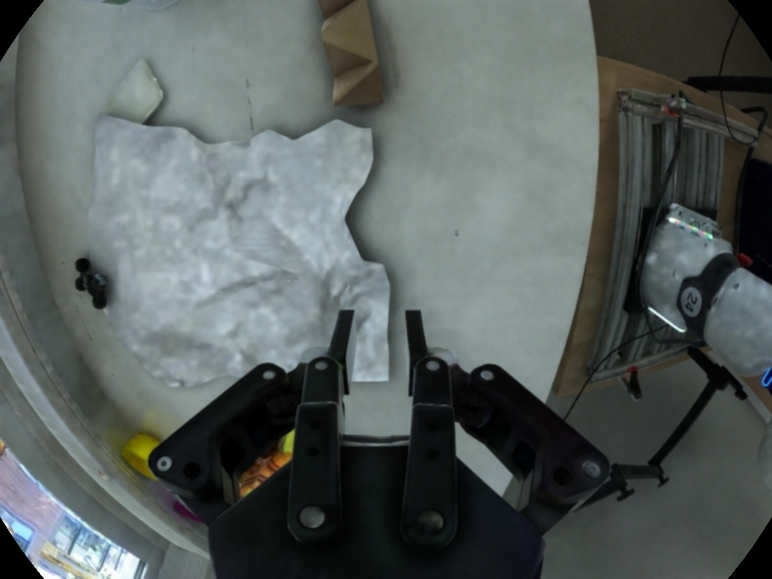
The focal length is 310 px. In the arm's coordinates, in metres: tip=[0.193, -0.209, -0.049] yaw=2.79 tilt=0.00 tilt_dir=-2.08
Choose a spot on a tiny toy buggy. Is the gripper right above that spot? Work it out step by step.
Tiny toy buggy: pixel (92, 287)
Going straight down, the gripper lands at: (380, 306)
Offset right in the image ≈ -0.209 m
Offset up in the image ≈ 0.018 m
Image right, in the arm's axes = (cos(yaw), sin(yaw)) = (cos(2.79), sin(2.79)) = (-0.939, 0.344)
Image up, in the arm's axes = (-sin(yaw), cos(yaw)) = (-0.344, -0.939)
Move = offset right * image right + offset up * image up = -0.209 * (-0.939, 0.344) + 0.018 * (-0.344, -0.939) = (0.190, -0.089) m
New position = tip + move = (0.193, -0.209) + (0.190, -0.089) = (0.383, -0.298) m
Length of the move = sqrt(0.190^2 + (-0.089)^2) = 0.210 m
Lined up (within 0.02 m)? 0.210 >= 0.02, so no
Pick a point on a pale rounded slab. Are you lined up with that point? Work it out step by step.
Pale rounded slab: pixel (139, 91)
Going straight down, the gripper lands at: (380, 306)
Offset right in the image ≈ -0.136 m
Offset up in the image ≈ 0.135 m
Image right, in the arm's axes = (cos(yaw), sin(yaw)) = (cos(2.79), sin(2.79)) = (-0.939, 0.344)
Image up, in the arm's axes = (-sin(yaw), cos(yaw)) = (-0.344, -0.939)
Move = offset right * image right + offset up * image up = -0.136 * (-0.939, 0.344) + 0.135 * (-0.344, -0.939) = (0.081, -0.174) m
New position = tip + move = (0.193, -0.209) + (0.081, -0.174) = (0.274, -0.383) m
Length of the move = sqrt(0.081^2 + (-0.174)^2) = 0.192 m
Lined up (within 0.02 m)? 0.192 >= 0.02, so no
